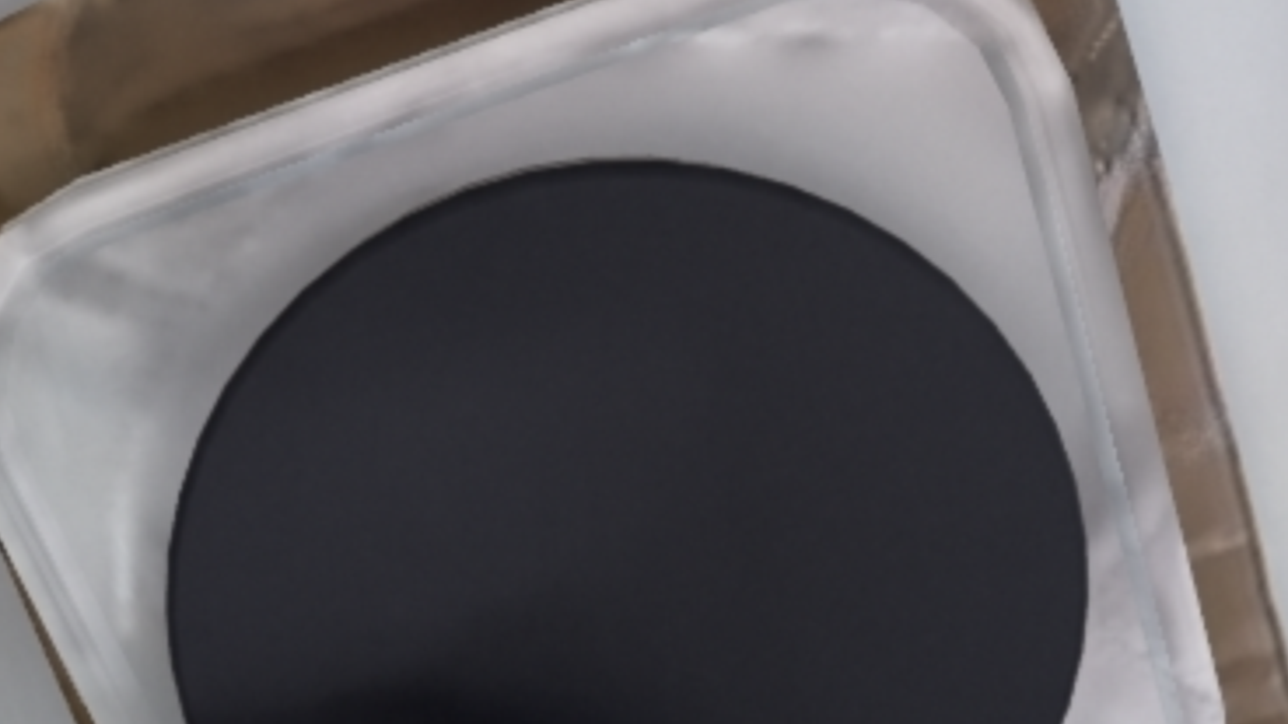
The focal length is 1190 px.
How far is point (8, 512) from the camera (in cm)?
14.1
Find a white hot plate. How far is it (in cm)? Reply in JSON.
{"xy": [635, 239], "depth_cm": 12.4}
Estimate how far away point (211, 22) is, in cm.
17.4
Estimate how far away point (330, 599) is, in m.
0.13
